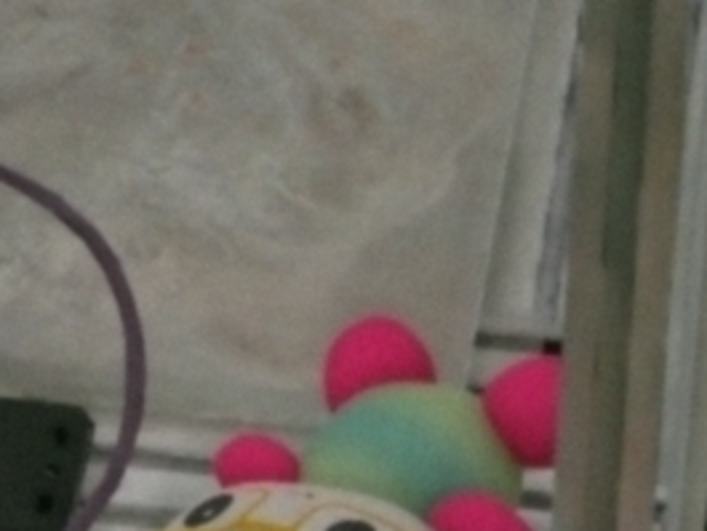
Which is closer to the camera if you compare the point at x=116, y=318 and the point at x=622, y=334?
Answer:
The point at x=622, y=334
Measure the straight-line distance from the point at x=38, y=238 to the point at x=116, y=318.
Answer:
5 centimeters
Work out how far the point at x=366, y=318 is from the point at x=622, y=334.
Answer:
45 centimeters
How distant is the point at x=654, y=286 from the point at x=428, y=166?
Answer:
62 centimeters
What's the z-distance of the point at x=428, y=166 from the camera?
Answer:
242 centimeters
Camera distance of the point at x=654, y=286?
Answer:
181 centimeters
